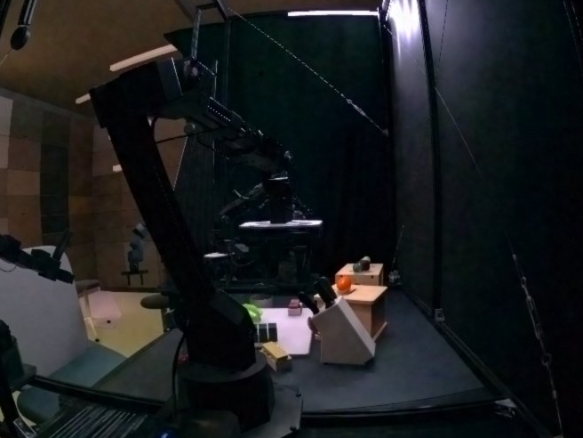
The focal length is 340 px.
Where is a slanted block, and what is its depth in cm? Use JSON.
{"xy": [353, 344], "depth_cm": 65.8}
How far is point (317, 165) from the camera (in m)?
1.461
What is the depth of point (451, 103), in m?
0.727
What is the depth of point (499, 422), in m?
0.428
